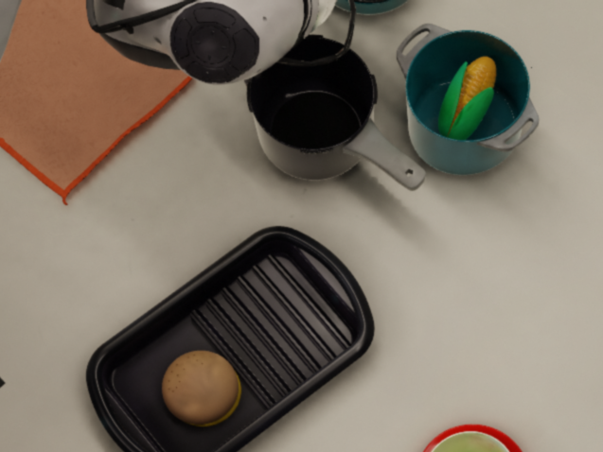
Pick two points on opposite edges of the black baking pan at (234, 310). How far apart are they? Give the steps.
True size ≈ 25.8 cm
Edges: (113, 440), (345, 266)
Apparent size = √((345 - 113)² + (440 - 266)²) = 290 px
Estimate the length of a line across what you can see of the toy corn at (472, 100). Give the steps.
True size ≈ 4.1 cm
Edges: (448, 88), (488, 108)
Apparent size = √((488 - 448)² + (108 - 88)²) = 45 px
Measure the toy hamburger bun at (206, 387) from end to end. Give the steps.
True size ≈ 6.7 cm
Edges: (162, 387), (238, 387)
Apparent size = 238 - 162 = 76 px
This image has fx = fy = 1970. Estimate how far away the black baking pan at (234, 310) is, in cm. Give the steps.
Depth = focal length · true size / apparent size = 1970 · 25.8 / 290 = 175.3 cm
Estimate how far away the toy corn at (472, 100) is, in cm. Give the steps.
Depth = focal length · true size / apparent size = 1970 · 4.1 / 45 = 179.5 cm
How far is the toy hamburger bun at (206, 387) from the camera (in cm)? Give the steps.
Depth = focal length · true size / apparent size = 1970 · 6.7 / 76 = 173.7 cm
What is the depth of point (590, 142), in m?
1.86
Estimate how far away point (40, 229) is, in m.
1.83
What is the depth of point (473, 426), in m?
1.75
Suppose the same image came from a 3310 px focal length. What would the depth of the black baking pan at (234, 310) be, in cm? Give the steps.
Depth = focal length · true size / apparent size = 3310 · 25.8 / 290 = 294.5 cm
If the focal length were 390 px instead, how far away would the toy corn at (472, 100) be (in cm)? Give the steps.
Depth = focal length · true size / apparent size = 390 · 4.1 / 45 = 35.5 cm
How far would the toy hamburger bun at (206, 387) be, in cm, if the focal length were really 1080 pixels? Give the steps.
Depth = focal length · true size / apparent size = 1080 · 6.7 / 76 = 95.2 cm
